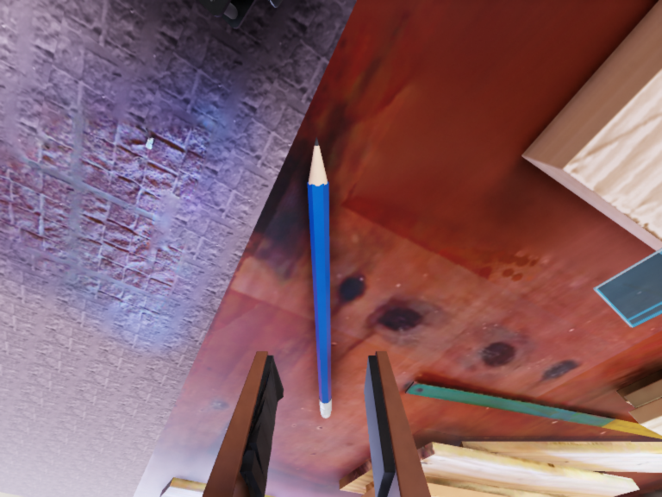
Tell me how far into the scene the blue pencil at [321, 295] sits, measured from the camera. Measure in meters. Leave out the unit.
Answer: 0.114
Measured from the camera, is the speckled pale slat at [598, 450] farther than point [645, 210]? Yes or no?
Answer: Yes.
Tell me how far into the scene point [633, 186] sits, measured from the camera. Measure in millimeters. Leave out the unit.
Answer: 76
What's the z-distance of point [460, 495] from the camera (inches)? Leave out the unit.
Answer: 7.6
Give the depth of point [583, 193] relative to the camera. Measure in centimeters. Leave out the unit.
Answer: 8.6
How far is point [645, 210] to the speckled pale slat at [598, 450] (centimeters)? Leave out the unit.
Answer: 22.4
